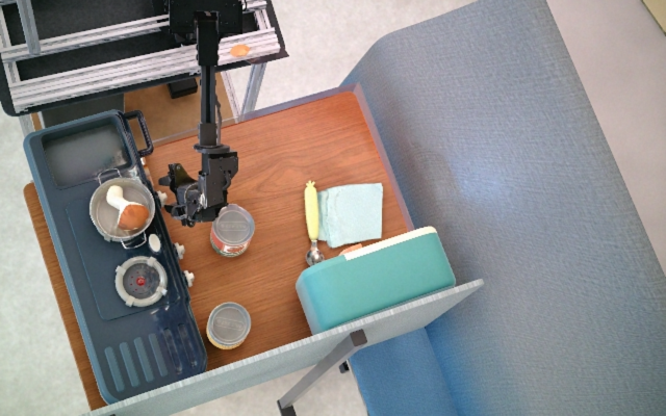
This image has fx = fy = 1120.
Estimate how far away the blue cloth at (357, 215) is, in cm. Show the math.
True size: about 10.8 cm
Edge pixels: (318, 216), (381, 215)
Apparent size = sqrt((381 - 318)^2 + (216 - 215)^2) = 63 px
Distance = focal length * true size / apparent size = 1120 * 10.8 / 63 = 192.0 cm
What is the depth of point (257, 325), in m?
1.815
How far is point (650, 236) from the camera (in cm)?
193.9
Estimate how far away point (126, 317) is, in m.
1.740
